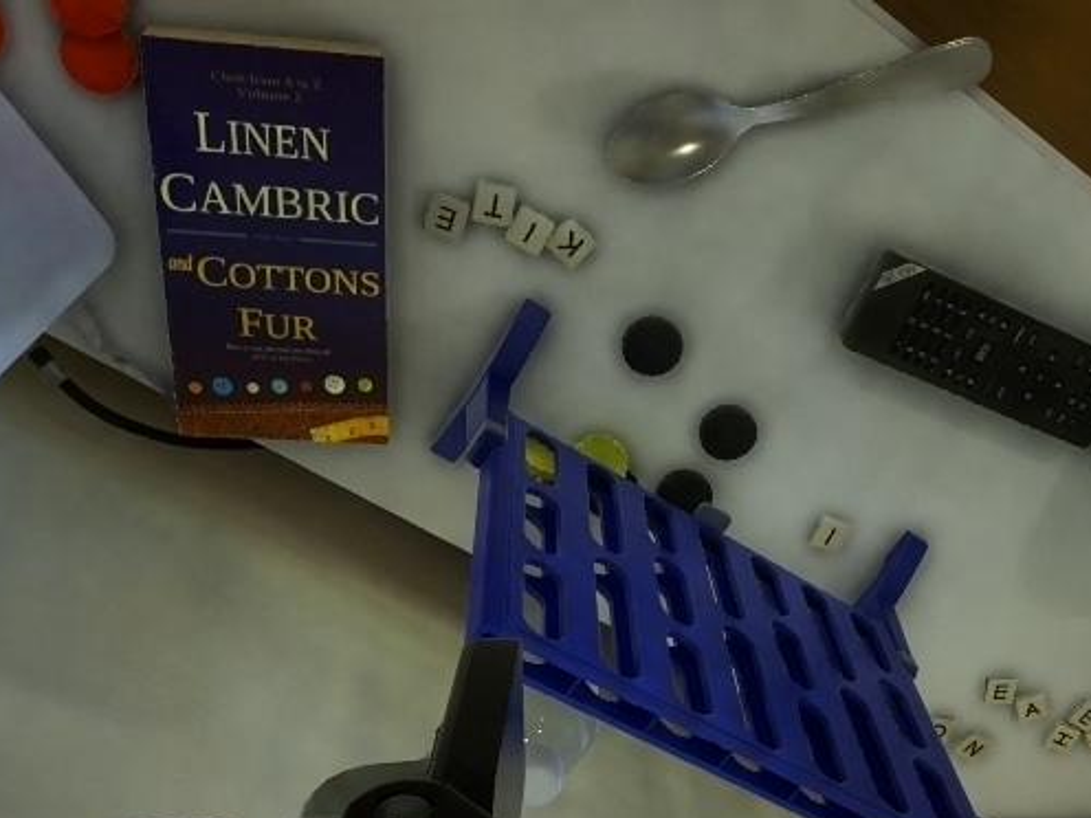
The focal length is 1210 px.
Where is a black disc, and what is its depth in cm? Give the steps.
Location: (660, 339)
Edges: (653, 314), (653, 376)
Size in the image = 376 − 314 = 62 px
Actual size ≈ 3.4 cm
Distance = focal length × actual size / size in the image = 1210 × 3.4 / 62 = 66.4 cm
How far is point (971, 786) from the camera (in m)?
0.824
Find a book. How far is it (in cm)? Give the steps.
Location: (293, 207)
Edges: (262, 35), (266, 439)
Size in the image = √((266 − 262)² + (439 − 35)²) = 404 px
Actual size ≈ 19.3 cm
Distance = focal length × actual size / size in the image = 1210 × 19.3 / 404 = 57.8 cm
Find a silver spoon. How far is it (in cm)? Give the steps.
Location: (687, 146)
Edges: (609, 159), (980, 38)
Size in the image = √((980 − 609)² + (159 − 38)²) = 390 px
Actual size ≈ 19.1 cm
Distance = focal length × actual size / size in the image = 1210 × 19.1 / 390 = 59.3 cm
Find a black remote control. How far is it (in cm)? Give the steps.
Location: (951, 337)
Edges: (966, 400), (1011, 303)
Size in the image = √((1011 − 966)² + (400 − 303)²) = 107 px
Actual size ≈ 5.6 cm
Distance = focal length × actual size / size in the image = 1210 × 5.6 / 107 = 63.3 cm
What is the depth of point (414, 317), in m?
0.626
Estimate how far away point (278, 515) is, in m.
0.700
